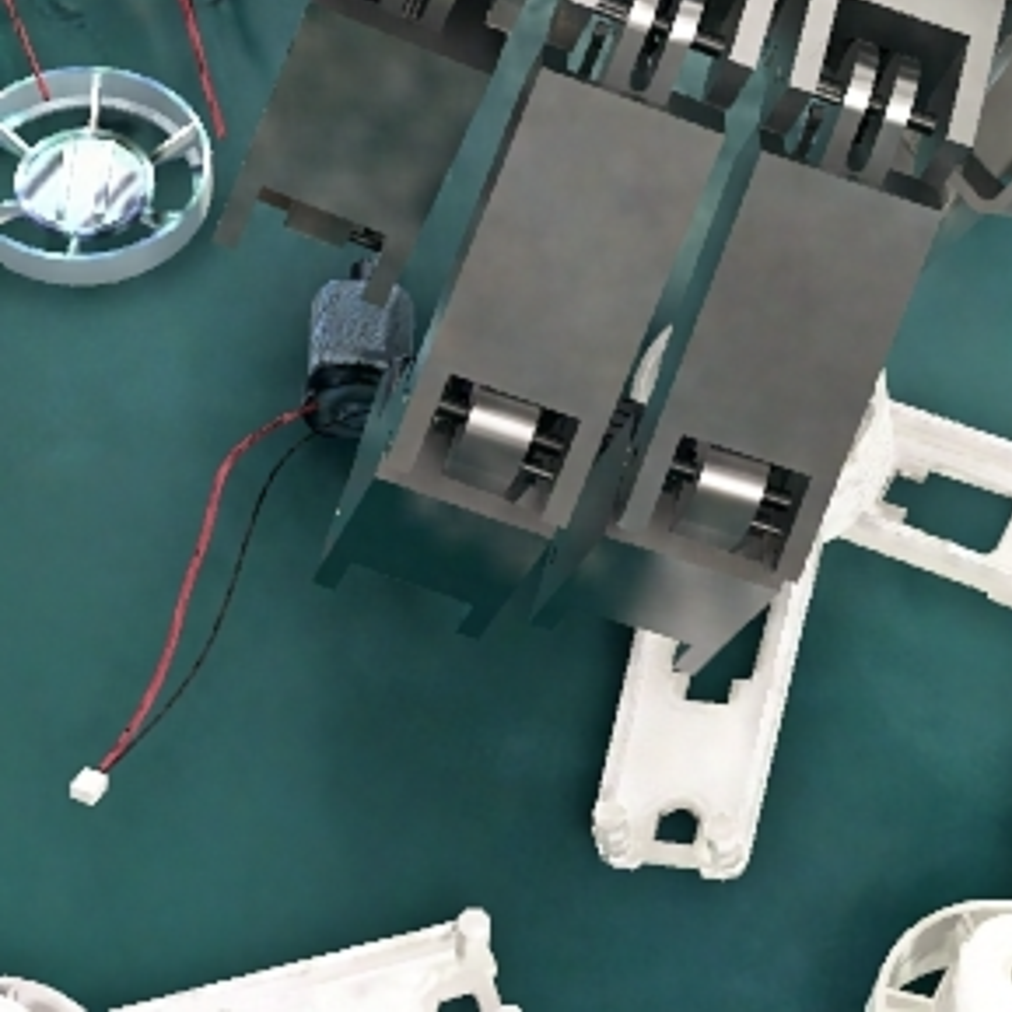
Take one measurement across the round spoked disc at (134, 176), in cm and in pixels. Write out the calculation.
Actual size ≈ 3.2 cm
Edge pixels: (14, 176), (213, 176)
Size in pixels = 213 - 14 = 199 px
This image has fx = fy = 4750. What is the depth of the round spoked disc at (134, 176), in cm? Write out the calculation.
Distance = focal length · actual size / size in pixels = 4750 · 3.2 / 199 = 76.4 cm
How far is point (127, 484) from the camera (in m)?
0.718
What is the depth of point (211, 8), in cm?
77.9
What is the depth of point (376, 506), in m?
0.626
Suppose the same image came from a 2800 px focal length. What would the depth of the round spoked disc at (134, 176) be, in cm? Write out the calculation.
Distance = focal length · actual size / size in pixels = 2800 · 3.2 / 199 = 45.0 cm
